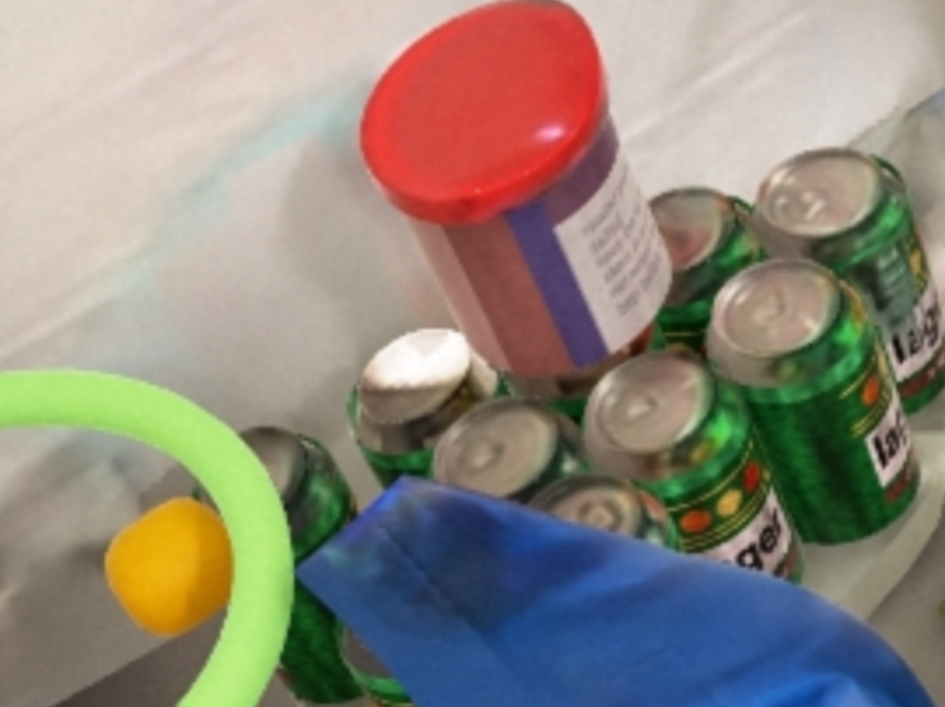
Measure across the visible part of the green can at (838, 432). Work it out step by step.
Actual span ≈ 12.2 cm
Edges: (755, 266), (885, 526)
Apparent span = √((885 - 755)² + (526 - 266)²) = 291 px
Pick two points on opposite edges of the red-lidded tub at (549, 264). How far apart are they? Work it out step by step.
Actual span ≈ 8.8 cm
Edges: (451, 311), (651, 217)
Apparent span = √((651 - 451)² + (311 - 217)²) = 221 px
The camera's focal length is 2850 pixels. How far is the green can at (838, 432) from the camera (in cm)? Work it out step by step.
Depth = focal length × actual span / apparent span = 2850 × 12.2 / 291 = 119.5 cm
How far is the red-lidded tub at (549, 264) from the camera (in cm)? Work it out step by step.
Depth = focal length × actual span / apparent span = 2850 × 8.8 / 221 = 113.5 cm
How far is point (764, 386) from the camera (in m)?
1.12
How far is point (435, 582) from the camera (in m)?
0.96
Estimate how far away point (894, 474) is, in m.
1.17
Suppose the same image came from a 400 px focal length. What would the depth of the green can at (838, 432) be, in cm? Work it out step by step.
Depth = focal length × actual span / apparent span = 400 × 12.2 / 291 = 16.8 cm
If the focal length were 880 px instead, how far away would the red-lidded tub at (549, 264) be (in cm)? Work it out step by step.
Depth = focal length × actual span / apparent span = 880 × 8.8 / 221 = 35.0 cm
